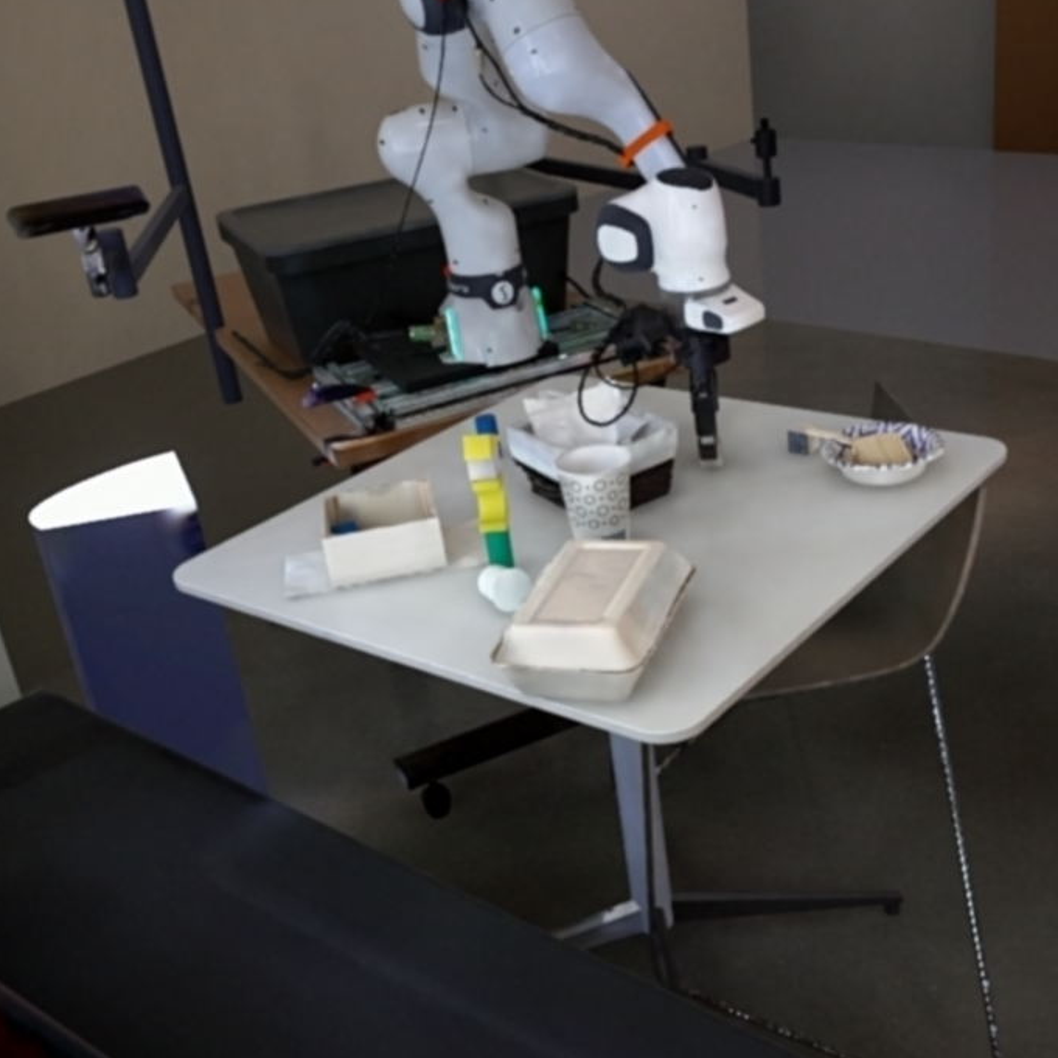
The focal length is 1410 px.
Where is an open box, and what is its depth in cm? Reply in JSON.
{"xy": [375, 552], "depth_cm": 160.9}
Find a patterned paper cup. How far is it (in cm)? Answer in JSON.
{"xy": [580, 469], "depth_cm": 163.1}
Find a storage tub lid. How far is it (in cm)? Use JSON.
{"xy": [327, 216], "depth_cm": 246.3}
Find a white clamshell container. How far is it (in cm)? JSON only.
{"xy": [619, 616], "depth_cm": 132.9}
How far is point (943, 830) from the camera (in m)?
2.28
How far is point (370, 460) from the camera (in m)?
2.10
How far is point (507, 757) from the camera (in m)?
2.58
